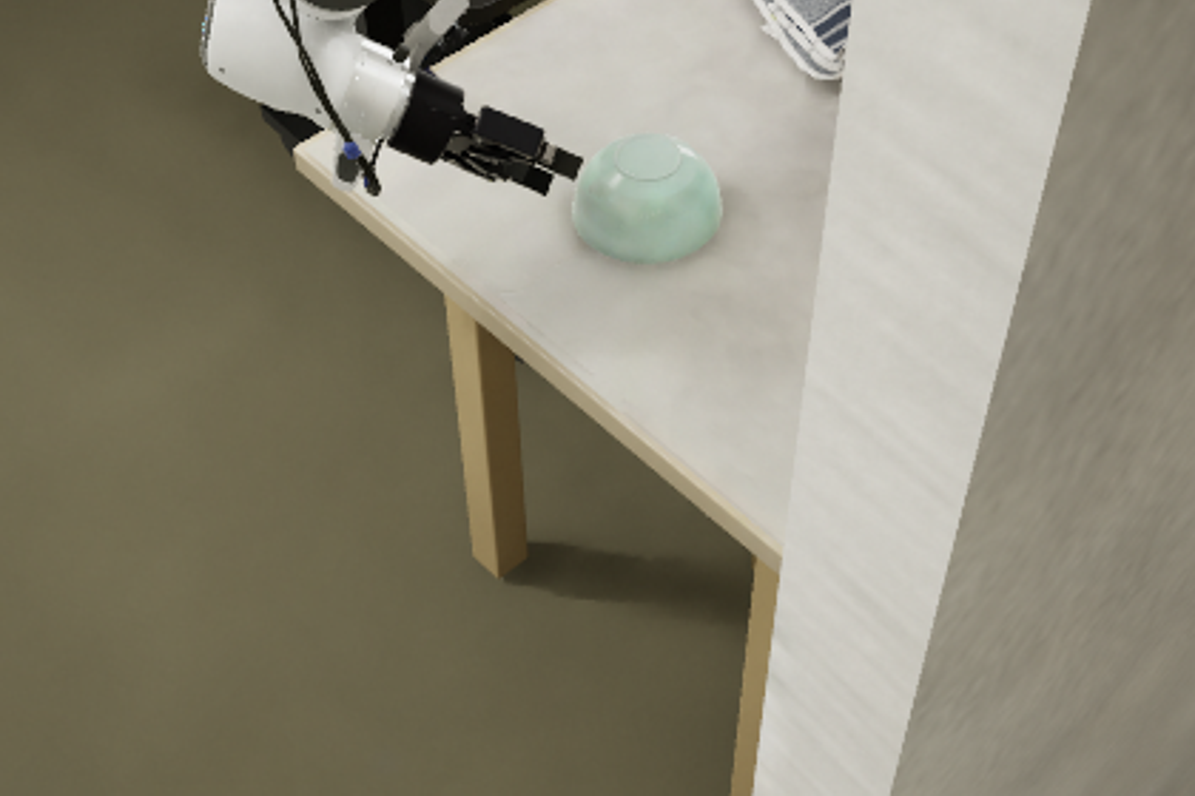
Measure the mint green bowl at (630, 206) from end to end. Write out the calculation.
Physical span: about 14.1 cm
Endpoints: (575, 199), (719, 199)
Span in pixels = 719 - 575 = 144 px
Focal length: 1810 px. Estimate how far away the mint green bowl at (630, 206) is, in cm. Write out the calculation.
Distance from the camera = focal length * physical span / span in pixels = 1810 * 14.1 / 144 = 177.2 cm
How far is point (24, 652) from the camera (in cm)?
237.1
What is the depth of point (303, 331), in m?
2.72
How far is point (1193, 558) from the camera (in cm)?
124.5
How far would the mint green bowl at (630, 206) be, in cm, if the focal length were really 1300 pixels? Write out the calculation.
Distance from the camera = focal length * physical span / span in pixels = 1300 * 14.1 / 144 = 127.3 cm
